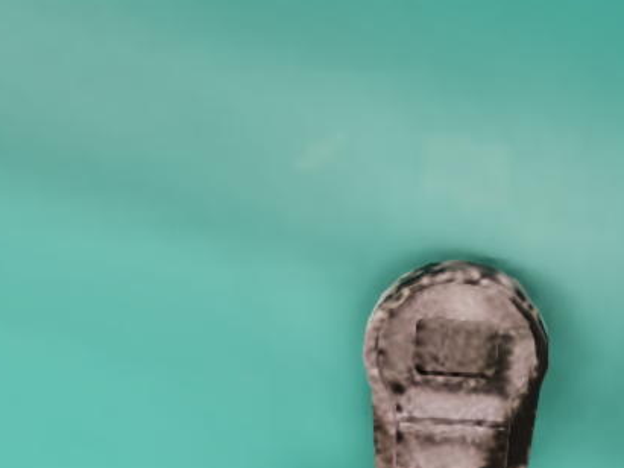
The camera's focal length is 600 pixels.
**Question:** depth of the surface at column 390, row 412
Give it in mm. Spell it out.
**Answer:** seventy millimetres

**Question:** depth of the surface at column 477, row 269
Give it in mm. Spell it out.
**Answer:** sixty-two millimetres

**Question:** depth of the surface at column 532, row 407
Give it in mm. Spell it out.
**Answer:** sixty-five millimetres

**Question:** depth of the surface at column 462, row 339
Give it in mm. Spell it out.
**Answer:** sixty-seven millimetres

**Question:** depth of the surface at column 441, row 298
Give it in mm. Spell it out.
**Answer:** sixty-five millimetres

